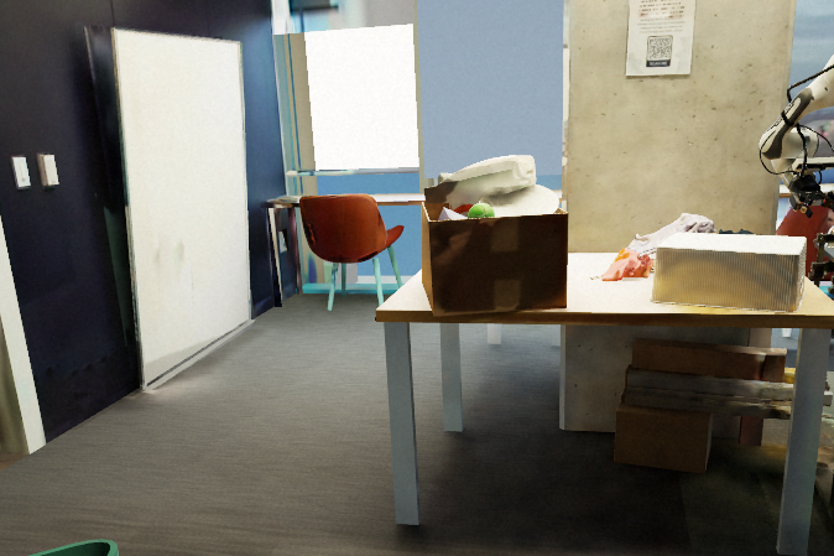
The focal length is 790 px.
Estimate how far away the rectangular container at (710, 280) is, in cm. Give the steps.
Physical size ≈ 38.9 cm
Edges: (654, 268), (805, 275)
Apparent size = √((805 - 654)² + (275 - 268)²) = 151 px
Distance = focal length × physical size / apparent size = 790 × 38.9 / 151 = 203.5 cm
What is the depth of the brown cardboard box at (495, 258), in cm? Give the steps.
Physical size ≈ 26.2 cm
Edges: (495, 217), (495, 311)
Apparent size = 311 - 217 = 94 px
Distance = focal length × physical size / apparent size = 790 × 26.2 / 94 = 220.2 cm
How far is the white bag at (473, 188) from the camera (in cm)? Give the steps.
Physical size ≈ 34.5 cm
Edges: (425, 203), (535, 171)
Apparent size = √((535 - 425)² + (203 - 171)²) = 115 px
Distance = focal length × physical size / apparent size = 790 × 34.5 / 115 = 237.0 cm
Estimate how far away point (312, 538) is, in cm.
250.5
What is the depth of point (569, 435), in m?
3.189
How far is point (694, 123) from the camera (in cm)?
278.6
